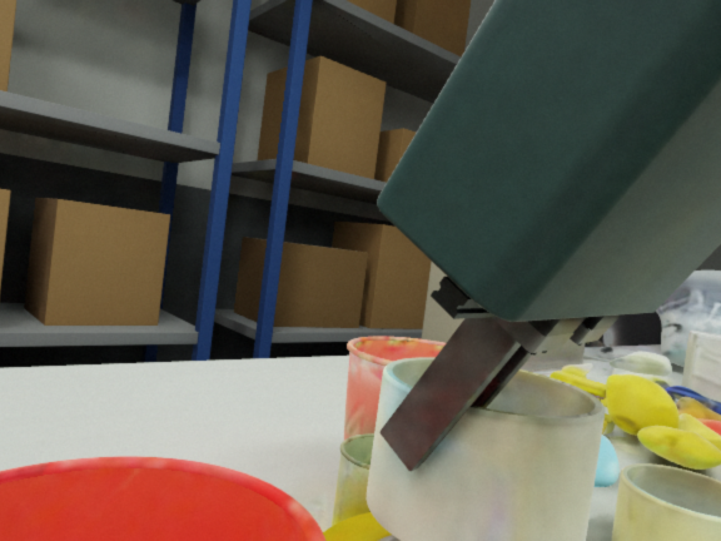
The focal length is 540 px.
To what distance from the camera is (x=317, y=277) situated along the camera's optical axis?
1.968 metres

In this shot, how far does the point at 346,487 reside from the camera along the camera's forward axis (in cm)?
30.6

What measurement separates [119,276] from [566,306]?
1628 mm

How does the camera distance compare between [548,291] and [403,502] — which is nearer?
[548,291]

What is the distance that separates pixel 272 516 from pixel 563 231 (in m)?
0.134

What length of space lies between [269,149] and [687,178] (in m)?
2.041

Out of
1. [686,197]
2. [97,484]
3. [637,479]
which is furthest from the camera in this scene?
[637,479]

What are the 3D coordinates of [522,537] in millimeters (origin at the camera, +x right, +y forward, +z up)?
(55, 181, -91)

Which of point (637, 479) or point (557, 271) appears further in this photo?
point (637, 479)

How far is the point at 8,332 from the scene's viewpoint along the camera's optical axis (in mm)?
1349

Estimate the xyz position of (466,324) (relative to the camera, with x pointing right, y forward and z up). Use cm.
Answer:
(3.4, 17.2, -1.7)

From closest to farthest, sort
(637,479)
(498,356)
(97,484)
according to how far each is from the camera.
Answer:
(498,356) < (97,484) < (637,479)

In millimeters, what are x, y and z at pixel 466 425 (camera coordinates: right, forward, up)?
(36, 183, -53)

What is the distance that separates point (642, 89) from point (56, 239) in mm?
1619

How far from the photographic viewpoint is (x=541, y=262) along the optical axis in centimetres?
9.6

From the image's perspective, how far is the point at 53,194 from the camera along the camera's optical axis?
183.0 centimetres

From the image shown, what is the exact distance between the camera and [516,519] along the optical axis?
181 mm

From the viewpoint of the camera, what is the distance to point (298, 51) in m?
1.714

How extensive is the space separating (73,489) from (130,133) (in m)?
1.440

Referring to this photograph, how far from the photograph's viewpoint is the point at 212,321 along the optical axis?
1.640 metres

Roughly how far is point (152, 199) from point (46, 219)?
50.2 centimetres

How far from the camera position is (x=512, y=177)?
0.319 ft

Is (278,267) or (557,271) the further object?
(278,267)
